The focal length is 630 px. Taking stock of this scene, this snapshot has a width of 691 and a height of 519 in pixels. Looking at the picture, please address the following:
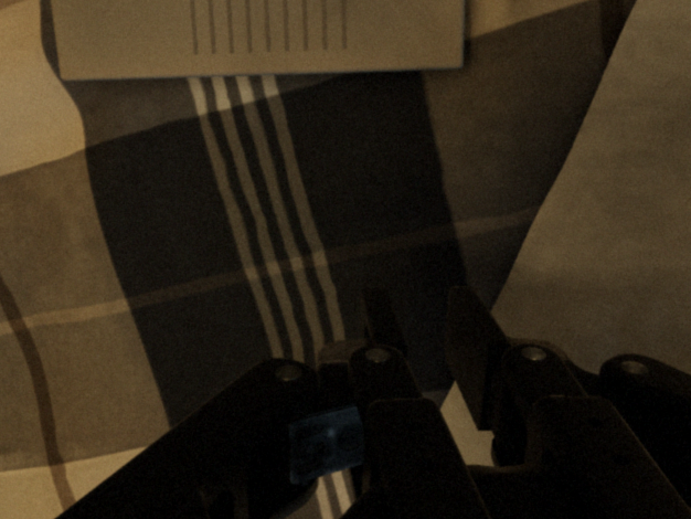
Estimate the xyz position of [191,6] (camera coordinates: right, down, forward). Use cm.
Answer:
(-6.2, -10.1, 24.7)

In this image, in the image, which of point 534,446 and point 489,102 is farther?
point 489,102

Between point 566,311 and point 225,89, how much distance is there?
0.554ft

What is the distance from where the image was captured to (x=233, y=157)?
0.283m

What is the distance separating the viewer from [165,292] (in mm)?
306

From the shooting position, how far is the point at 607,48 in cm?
24.0

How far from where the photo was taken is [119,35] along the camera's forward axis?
256mm

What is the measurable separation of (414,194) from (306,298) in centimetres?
7.5

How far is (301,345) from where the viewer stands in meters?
0.312

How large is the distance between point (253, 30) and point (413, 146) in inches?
3.20

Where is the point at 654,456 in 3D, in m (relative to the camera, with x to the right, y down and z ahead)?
(0.064, 0.041, 0.131)

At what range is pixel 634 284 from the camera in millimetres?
216

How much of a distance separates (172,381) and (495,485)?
0.829 ft

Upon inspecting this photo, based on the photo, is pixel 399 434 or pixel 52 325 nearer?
pixel 399 434

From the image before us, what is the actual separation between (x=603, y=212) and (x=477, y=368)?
10.2 centimetres

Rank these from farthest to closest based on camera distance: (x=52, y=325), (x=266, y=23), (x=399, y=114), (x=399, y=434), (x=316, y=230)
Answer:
1. (x=52, y=325)
2. (x=316, y=230)
3. (x=399, y=114)
4. (x=266, y=23)
5. (x=399, y=434)

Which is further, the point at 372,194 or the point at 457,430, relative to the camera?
the point at 372,194

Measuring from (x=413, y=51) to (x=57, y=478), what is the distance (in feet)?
0.950

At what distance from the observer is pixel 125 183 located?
0.289 meters

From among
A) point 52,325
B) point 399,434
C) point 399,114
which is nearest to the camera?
point 399,434

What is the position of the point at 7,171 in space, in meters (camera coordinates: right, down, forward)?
(-0.170, -0.044, 0.311)

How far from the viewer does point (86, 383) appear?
327mm

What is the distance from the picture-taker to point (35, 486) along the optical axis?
34.6 centimetres
